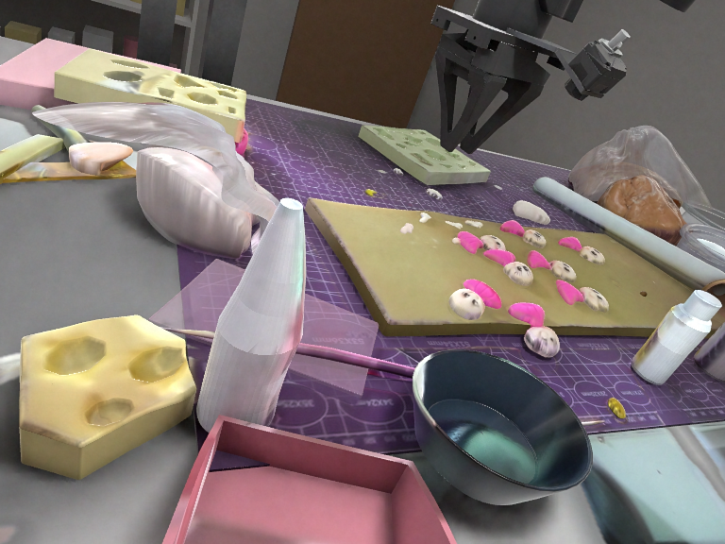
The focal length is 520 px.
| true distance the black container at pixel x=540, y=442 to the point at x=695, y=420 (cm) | 15.0 |
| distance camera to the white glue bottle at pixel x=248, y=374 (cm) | 18.2 |
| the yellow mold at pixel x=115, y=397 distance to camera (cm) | 18.4 |
